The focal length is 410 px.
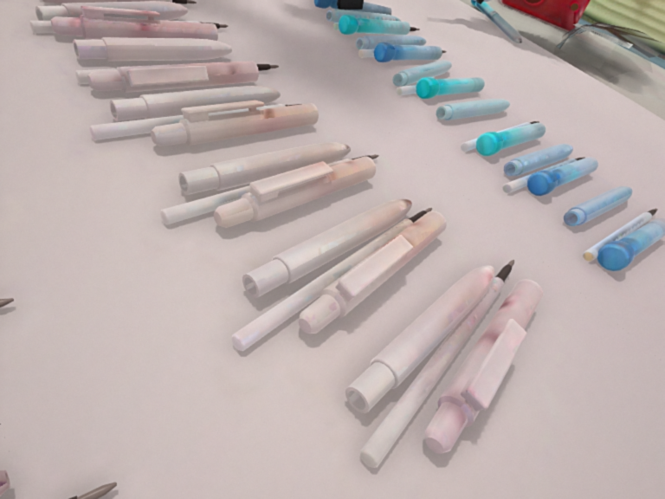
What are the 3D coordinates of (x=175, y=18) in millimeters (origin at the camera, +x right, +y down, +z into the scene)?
(-97, -143, 252)

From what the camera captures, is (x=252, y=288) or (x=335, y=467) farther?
(x=252, y=288)

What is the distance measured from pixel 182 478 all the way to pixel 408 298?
0.090m

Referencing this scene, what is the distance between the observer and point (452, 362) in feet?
0.440

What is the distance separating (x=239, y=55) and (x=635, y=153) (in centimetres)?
31.6

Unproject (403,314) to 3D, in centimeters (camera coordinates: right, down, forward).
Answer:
(2.5, 2.3, 14.2)

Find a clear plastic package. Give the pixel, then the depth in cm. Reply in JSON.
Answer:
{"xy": [616, 56], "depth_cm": 48.1}

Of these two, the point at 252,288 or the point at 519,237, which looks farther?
the point at 519,237

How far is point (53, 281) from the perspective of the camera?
114mm

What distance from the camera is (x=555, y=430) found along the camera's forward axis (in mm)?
127

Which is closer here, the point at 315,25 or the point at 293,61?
the point at 293,61

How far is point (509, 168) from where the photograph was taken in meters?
0.238

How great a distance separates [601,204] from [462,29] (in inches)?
12.66

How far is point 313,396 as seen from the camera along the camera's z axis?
4.43 inches

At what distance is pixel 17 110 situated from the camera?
0.158 metres

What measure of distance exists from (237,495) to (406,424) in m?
0.047

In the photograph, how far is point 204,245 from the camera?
0.138 m

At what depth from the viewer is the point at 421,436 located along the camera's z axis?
11.4 centimetres
